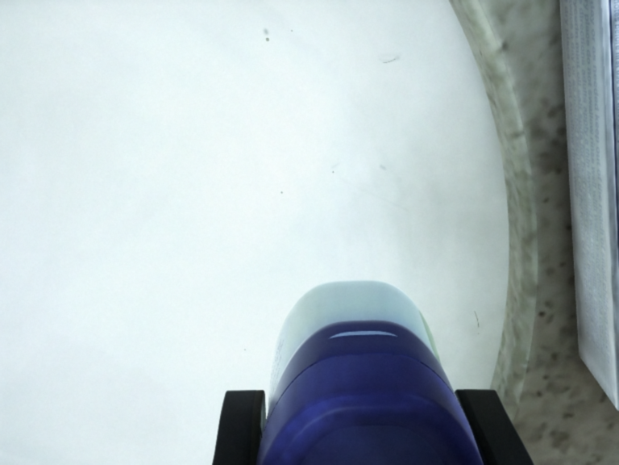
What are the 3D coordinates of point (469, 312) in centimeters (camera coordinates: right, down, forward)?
(6.5, 3.2, 27.4)

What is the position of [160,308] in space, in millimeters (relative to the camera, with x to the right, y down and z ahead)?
(-76, 39, 343)

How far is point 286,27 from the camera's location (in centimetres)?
27.3

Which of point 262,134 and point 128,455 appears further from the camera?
point 128,455

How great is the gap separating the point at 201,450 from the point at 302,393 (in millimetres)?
288

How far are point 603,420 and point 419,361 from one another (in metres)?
0.17

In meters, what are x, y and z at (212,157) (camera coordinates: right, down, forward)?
(-0.046, -0.035, 0.316)

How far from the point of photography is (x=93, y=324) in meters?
0.35

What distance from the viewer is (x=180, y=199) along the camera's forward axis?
32.6 centimetres

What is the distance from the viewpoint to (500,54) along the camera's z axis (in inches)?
7.33

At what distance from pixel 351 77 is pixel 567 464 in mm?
166

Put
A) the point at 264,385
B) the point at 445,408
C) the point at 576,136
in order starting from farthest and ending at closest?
1. the point at 264,385
2. the point at 576,136
3. the point at 445,408

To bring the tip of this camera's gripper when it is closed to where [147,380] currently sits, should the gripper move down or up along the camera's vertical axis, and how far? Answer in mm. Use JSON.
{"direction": "down", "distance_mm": 41}

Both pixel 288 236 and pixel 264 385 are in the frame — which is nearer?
pixel 288 236

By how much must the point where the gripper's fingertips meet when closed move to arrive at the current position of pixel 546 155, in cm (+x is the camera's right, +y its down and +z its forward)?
(6.1, -5.9, 7.5)

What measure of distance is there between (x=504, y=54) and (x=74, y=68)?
0.21 metres

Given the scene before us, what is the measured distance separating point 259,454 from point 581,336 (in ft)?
0.49

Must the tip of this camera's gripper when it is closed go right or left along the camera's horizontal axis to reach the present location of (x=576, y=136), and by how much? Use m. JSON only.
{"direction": "right", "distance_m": 0.065}

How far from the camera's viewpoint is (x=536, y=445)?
0.23 m

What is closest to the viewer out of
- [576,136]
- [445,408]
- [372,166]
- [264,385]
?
[445,408]

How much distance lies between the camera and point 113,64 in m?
0.31

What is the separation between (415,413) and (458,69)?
0.554ft

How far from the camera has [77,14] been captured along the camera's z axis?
29.9 cm

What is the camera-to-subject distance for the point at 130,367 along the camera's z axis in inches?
13.88

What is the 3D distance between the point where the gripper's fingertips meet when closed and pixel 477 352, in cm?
16.0

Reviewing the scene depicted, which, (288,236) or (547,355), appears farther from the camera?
(288,236)

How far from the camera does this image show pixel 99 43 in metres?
0.30
